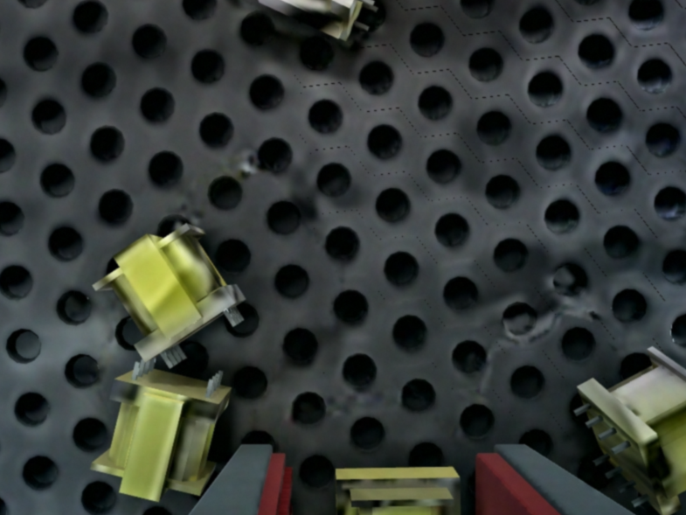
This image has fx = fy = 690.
Measured from the camera, the spot at column 476, row 31 is 10.9 cm away.
From the viewpoint of this photo, the spot at column 181, row 52 is 10.7 cm away.
From the viewpoint of this photo, the spot at column 232, row 442 is 10.6 cm away.
The spot at column 613, row 4 appears at a camera distance of 11.0 cm.
Measured from the camera, the spot at column 457, row 283 is 11.0 cm away.
The depth at the spot at column 350, row 339 is 10.7 cm.
